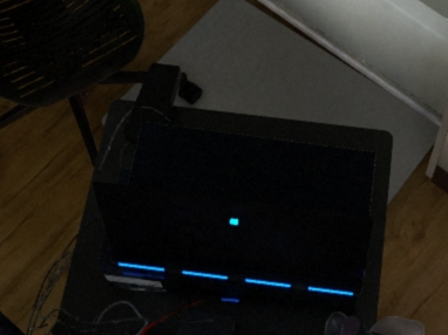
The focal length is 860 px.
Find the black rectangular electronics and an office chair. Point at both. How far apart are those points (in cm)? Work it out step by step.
Black rectangular electronics: at (180, 190), depth: about 160.0 cm
Office chair: at (41, 45), depth: about 216.0 cm
Difference in the image plane: about 60.3 cm
Depth difference = 216.0 - 160.0 = 56.0 cm
Total distance = sqrt(difference in the image plane^2 + depth difference^2) = sqrt(60.3^2 + 56.0^2) = 82.3 cm
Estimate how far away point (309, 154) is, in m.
1.65
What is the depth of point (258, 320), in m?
1.66
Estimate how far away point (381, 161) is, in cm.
181.4
